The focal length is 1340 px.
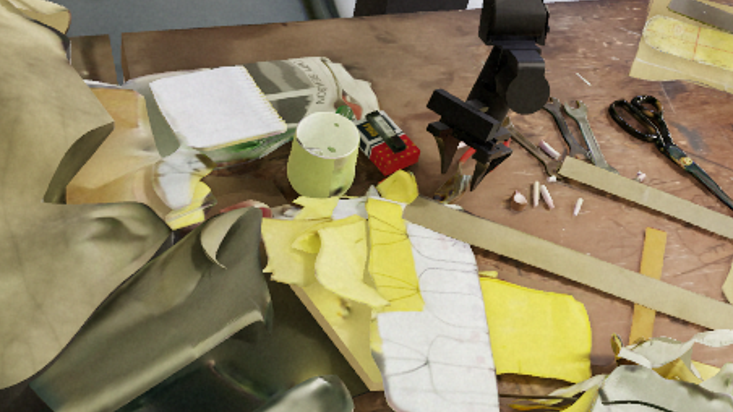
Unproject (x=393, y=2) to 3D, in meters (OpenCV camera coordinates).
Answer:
(0.042, -0.326, 2.167)

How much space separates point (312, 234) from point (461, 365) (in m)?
0.262

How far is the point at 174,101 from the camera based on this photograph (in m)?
1.875

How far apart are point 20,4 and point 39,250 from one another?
20.06 inches

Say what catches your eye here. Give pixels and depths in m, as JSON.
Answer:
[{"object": "red handled pliers", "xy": [446, 197], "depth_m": 1.856}, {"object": "olive-brown cloth", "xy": [182, 304], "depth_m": 1.601}, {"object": "green mug", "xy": [333, 127], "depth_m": 1.842}]

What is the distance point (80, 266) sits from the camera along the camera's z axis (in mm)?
1567

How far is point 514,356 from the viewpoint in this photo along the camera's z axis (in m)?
1.689

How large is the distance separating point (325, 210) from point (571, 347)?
0.368 m

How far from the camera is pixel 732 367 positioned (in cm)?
167.6

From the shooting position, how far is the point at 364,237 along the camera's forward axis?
176.6 cm

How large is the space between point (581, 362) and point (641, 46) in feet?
2.090

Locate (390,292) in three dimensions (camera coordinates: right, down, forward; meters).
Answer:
(0.029, 0.109, 1.689)

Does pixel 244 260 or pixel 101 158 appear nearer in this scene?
pixel 244 260

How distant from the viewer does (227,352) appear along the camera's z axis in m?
1.642

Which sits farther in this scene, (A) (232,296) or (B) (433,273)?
(B) (433,273)

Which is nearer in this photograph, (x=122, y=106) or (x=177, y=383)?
(x=177, y=383)

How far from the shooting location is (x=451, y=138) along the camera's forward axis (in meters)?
1.829

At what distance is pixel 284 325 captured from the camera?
5.519 feet
